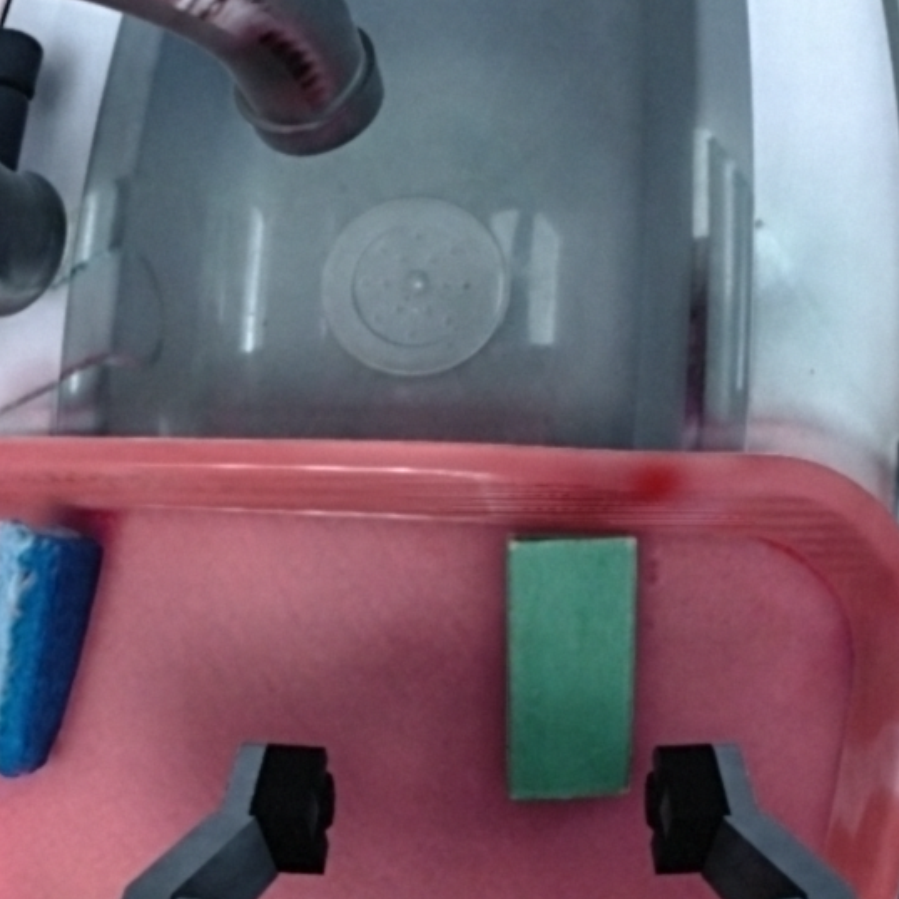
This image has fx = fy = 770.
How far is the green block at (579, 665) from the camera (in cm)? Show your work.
Real size ≈ 2.9 cm
Edge pixels: (506, 665), (632, 665)
Size in pixels = 632 - 506 = 126 px
Distance from the camera = focal length × real size / size in pixels = 770 × 2.9 / 126 = 17.7 cm
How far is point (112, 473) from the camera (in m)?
0.167
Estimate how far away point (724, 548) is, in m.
0.181
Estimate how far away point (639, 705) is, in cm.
18.4
